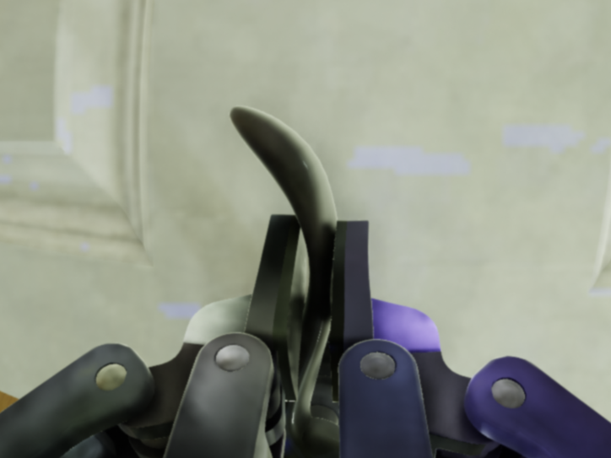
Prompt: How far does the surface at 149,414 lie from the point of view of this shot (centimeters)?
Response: Roughly 6.1 centimeters.

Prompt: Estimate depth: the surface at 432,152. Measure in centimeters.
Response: Somewhere near 13.9 centimeters.

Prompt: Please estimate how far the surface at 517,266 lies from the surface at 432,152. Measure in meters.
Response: About 0.053 meters apart.

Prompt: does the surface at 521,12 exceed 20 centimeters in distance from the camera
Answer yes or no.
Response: No

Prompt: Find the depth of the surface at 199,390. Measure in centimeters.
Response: Estimated at 5.9 centimeters.

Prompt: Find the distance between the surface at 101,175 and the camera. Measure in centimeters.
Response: I'd say 16.9 centimeters.

